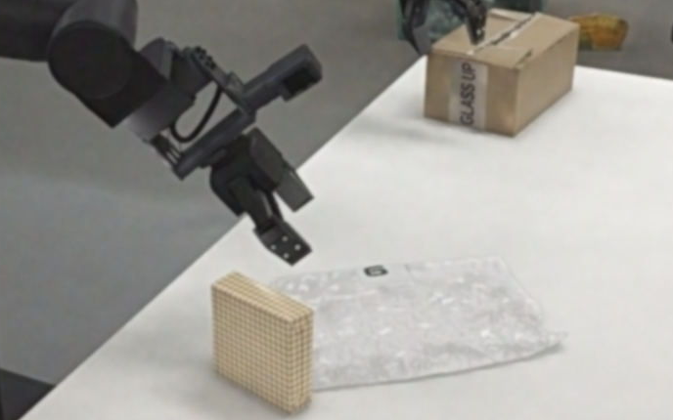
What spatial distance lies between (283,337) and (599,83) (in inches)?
38.01

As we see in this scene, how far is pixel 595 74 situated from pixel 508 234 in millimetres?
569

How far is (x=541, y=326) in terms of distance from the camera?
53.26 inches

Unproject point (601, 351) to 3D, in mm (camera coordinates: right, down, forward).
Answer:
(263, 140, 1312)

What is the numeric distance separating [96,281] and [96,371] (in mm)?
1814

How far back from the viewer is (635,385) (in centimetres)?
125.9

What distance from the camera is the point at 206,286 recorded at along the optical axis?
1419mm

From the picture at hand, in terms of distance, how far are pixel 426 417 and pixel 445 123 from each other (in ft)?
2.284

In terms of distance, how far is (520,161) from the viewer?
1719 mm

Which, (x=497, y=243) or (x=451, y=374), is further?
(x=497, y=243)

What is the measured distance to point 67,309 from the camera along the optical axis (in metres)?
2.948

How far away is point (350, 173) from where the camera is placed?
5.511 feet

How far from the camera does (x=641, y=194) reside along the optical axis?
64.31 inches

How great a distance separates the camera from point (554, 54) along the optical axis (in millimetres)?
1836

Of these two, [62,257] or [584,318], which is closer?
[584,318]

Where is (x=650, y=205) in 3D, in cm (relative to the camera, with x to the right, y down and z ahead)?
(38.3, -0.5, 160.7)
